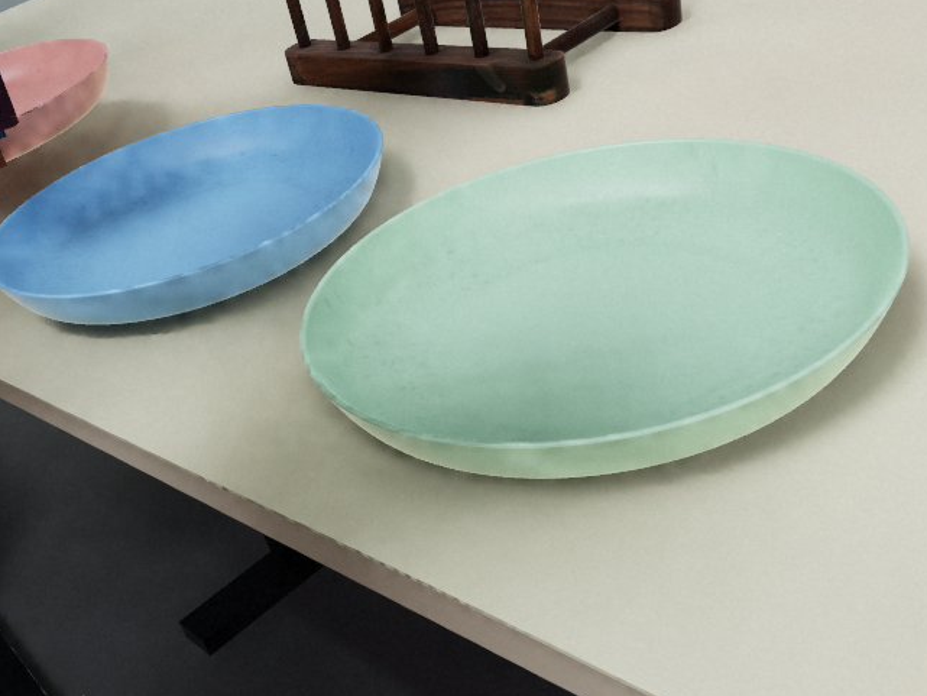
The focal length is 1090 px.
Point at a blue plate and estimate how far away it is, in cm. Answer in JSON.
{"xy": [141, 252], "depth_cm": 52.4}
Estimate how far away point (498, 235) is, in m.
0.433
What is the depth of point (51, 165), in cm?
68.8
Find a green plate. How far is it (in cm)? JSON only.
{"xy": [616, 272], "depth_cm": 39.6}
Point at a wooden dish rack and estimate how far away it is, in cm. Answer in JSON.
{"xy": [423, 0], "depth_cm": 58.8}
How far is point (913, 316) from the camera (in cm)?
34.0
